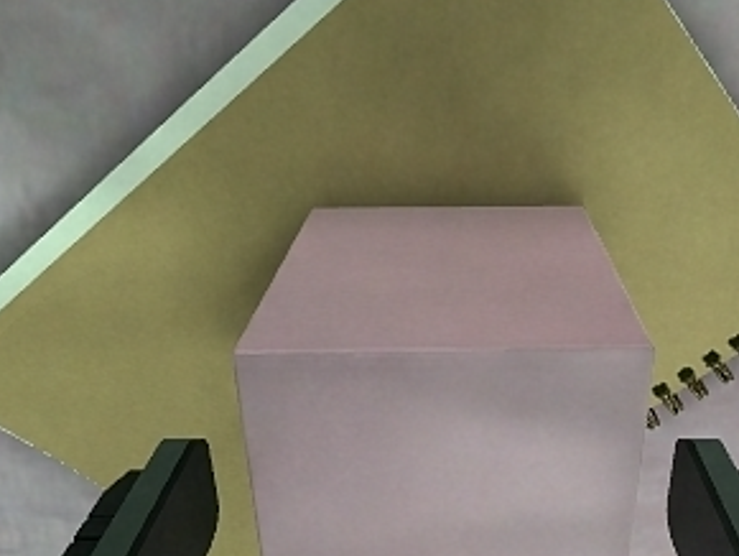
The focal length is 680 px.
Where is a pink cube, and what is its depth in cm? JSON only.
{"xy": [480, 355], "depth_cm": 10.9}
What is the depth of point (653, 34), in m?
0.157
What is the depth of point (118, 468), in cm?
20.1
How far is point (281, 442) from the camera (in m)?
0.115
